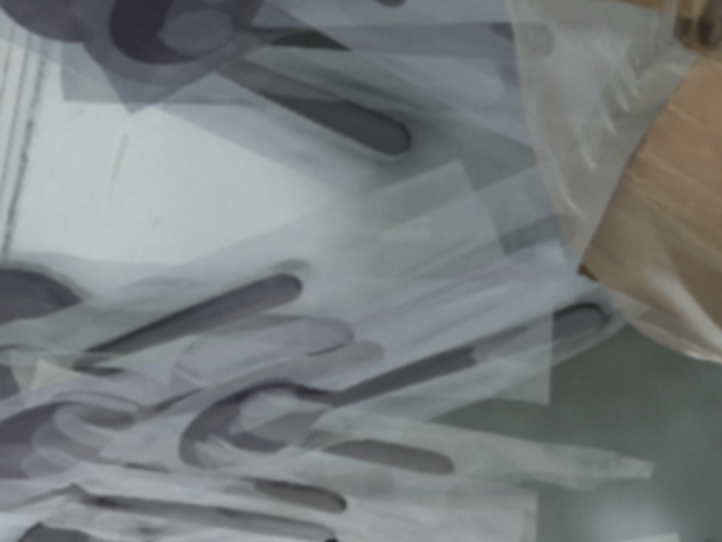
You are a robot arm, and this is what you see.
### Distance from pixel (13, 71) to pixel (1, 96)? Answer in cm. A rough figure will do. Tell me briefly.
1 cm

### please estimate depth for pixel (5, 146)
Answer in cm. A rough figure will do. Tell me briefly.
Estimated at 41 cm.

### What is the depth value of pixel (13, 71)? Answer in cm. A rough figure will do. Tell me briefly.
Looks like 40 cm.

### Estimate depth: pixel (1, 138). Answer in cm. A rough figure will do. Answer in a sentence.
The camera is 41 cm from pixel (1, 138).

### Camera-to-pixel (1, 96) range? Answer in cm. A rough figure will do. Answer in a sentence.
It's 41 cm away.

